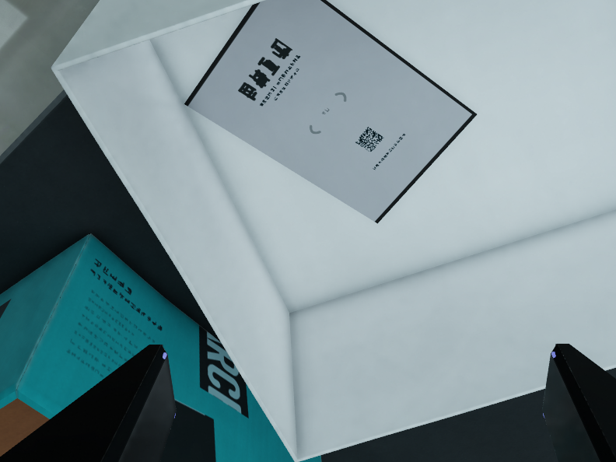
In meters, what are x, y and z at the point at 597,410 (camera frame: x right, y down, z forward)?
(0.053, 0.033, 0.118)

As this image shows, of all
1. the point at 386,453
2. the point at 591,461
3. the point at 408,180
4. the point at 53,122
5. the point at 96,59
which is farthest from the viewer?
the point at 386,453

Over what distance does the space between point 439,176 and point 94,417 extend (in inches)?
14.90

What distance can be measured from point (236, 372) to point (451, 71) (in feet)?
0.995

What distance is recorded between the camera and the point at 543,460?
27.01 inches

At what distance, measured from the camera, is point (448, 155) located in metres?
0.458

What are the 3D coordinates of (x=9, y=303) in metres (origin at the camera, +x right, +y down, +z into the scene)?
(-0.211, 0.051, 0.479)

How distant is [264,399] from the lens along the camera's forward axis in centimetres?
40.2

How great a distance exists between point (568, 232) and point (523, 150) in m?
0.084

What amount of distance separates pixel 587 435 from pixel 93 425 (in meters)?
0.089

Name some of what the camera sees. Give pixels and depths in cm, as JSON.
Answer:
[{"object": "white paper card", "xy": [305, 75], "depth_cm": 41.7}]

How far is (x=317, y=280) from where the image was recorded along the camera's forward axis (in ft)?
1.706

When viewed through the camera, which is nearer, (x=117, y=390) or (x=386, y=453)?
(x=117, y=390)

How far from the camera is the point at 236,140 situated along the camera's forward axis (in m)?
0.444

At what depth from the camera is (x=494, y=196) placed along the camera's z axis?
48.1cm

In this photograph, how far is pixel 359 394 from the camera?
45.0 centimetres

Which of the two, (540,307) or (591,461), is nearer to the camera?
(591,461)

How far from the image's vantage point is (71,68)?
0.921 feet
